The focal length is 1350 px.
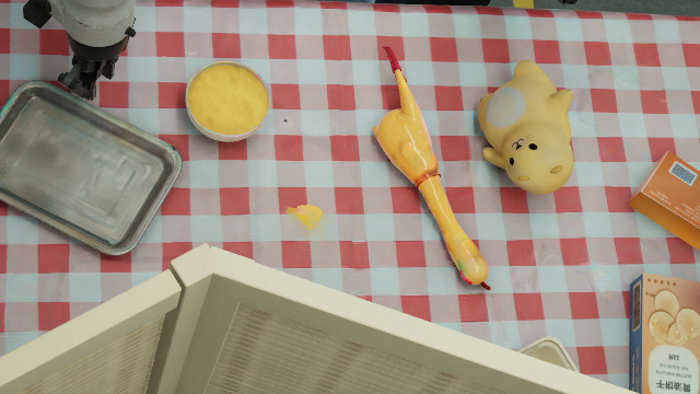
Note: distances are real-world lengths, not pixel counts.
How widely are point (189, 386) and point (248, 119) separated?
0.882 metres

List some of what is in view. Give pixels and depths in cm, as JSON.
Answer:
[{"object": "bowl", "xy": [220, 137], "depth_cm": 181.1}, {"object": "silver metal tray", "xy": [57, 196], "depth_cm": 178.6}, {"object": "orange rubber chicken", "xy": [417, 162], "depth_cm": 184.4}, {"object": "yellow food", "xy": [217, 96], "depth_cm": 183.9}, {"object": "yellow plush toy", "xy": [531, 145], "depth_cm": 179.4}]

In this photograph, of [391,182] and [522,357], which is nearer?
[522,357]

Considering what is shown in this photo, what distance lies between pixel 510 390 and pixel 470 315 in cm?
102.5

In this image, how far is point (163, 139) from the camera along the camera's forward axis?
184.9 cm

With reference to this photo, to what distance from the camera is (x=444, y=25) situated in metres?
2.001

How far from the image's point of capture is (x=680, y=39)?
6.800 ft

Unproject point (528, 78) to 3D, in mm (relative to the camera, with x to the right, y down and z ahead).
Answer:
(249, -166, 1877)

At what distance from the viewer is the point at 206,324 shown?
85.4 centimetres

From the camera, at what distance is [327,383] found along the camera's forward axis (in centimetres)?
92.5

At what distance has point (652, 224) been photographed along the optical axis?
193.2cm

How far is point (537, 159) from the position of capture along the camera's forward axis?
70.31 inches

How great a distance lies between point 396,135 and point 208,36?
31.1 cm

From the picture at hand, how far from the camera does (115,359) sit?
0.866 metres

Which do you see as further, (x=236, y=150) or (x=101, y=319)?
(x=236, y=150)

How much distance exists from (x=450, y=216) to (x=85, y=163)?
499 mm

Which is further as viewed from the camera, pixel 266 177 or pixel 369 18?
pixel 369 18

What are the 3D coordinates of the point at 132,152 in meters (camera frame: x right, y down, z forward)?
(-0.295, -0.060, 1.831)
